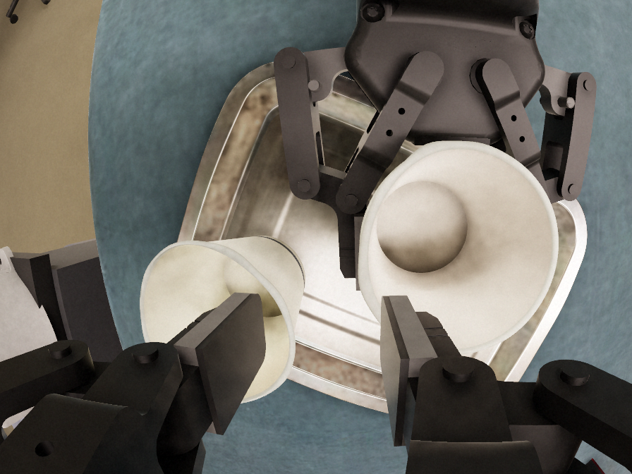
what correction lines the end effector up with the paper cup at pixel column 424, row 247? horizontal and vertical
Right: 4.9 centimetres and up: 0.5 centimetres.
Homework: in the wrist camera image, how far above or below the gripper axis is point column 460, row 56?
Up: 9.0 centimetres.
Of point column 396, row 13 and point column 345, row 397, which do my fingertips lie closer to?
Point column 396, row 13.
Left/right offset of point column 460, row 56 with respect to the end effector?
Right: 5.0 centimetres.
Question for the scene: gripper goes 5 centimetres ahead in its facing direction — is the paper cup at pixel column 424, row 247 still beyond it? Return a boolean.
True
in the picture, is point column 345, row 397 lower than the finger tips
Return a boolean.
True.
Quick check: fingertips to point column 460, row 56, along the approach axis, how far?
3.3 centimetres.
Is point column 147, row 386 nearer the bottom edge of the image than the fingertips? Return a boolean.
True.
